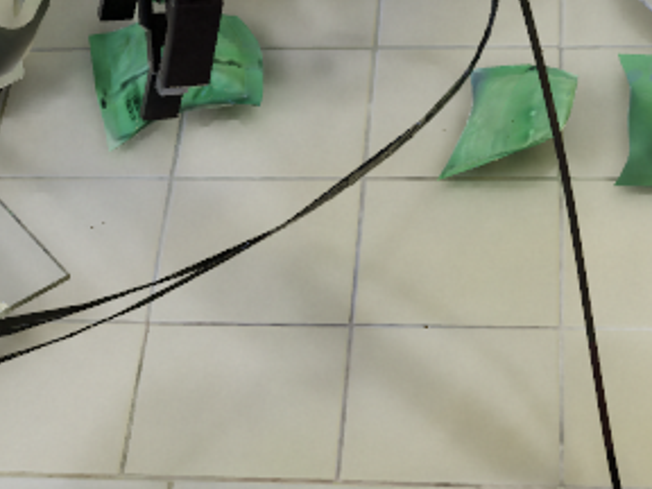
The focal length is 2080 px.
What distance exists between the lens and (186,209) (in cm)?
118.7

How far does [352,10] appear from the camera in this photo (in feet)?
4.254

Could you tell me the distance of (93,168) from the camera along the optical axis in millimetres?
1216

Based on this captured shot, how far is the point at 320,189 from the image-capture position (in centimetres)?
119.1

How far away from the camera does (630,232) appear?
1152 millimetres

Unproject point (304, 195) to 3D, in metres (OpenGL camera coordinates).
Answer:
(-0.012, 0.028, -1.188)

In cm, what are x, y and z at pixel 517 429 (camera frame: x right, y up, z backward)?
(9.7, -9.4, -106.3)

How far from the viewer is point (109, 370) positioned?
1.108 m

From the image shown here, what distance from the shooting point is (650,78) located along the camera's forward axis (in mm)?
1210

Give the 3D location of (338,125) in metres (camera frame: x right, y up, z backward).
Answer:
(0.007, 0.070, -1.226)

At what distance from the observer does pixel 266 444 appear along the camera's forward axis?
1067mm

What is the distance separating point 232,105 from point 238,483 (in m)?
0.281

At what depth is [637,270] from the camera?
3.715ft
